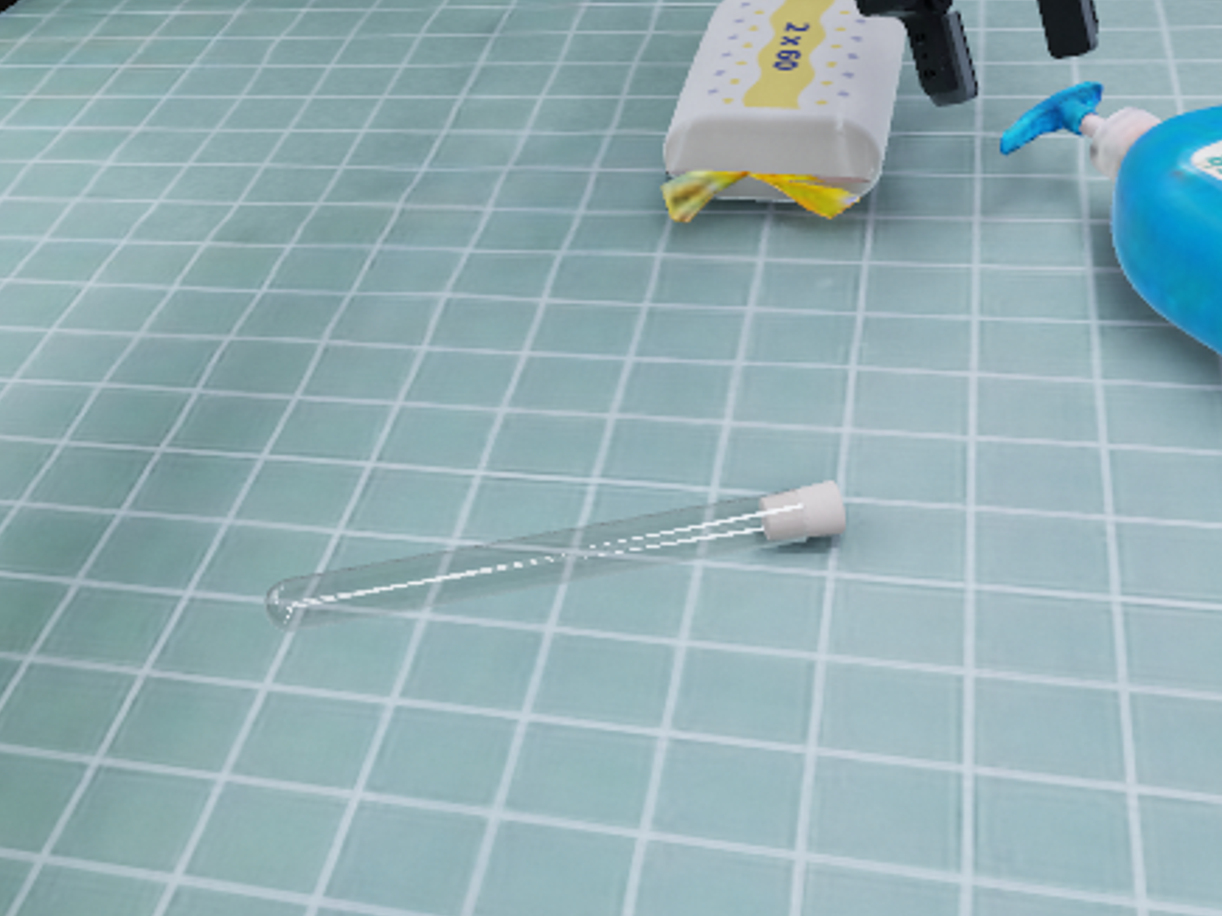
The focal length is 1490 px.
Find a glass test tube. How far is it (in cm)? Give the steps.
Pixel: (644, 535)
Endpoints: (264, 609), (806, 513)
Span in pixels = √((806 - 264)² + (609 - 513)²) = 550 px
Physical span ≈ 19.6 cm
Distance = focal length × physical span / span in pixels = 1490 × 19.6 / 550 = 53.1 cm
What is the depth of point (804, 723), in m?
0.482
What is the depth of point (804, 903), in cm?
43.3
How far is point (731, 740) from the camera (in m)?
0.481
